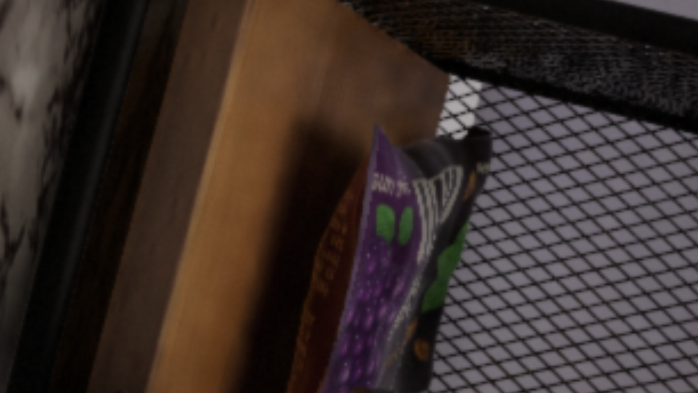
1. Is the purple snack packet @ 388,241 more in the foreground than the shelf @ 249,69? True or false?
False
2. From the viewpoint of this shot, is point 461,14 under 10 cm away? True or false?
False
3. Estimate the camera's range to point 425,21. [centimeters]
21.4 cm
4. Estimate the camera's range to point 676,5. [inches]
16.7 in
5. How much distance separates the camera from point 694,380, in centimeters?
46.3 cm
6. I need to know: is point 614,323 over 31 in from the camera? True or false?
False
